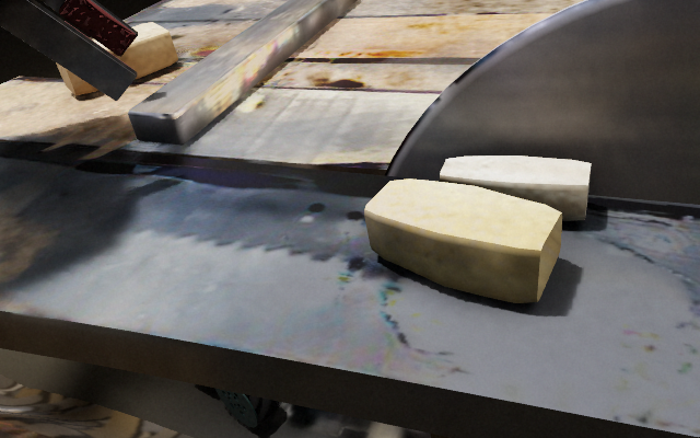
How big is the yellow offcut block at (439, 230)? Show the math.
Real size ~ 7.6 cm
Edges: (364, 212), (556, 260)
Apparent size = sqrt((556 - 364)**2 + (260 - 212)**2) = 198 px
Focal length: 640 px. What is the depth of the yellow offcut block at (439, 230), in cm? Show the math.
Depth = focal length * real size / apparent size = 640 * 7.6 / 198 = 24.6 cm
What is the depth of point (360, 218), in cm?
30.0
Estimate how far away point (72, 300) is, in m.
0.278
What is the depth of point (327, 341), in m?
0.238
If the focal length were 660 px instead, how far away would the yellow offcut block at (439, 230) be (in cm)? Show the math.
Depth = focal length * real size / apparent size = 660 * 7.6 / 198 = 25.3 cm
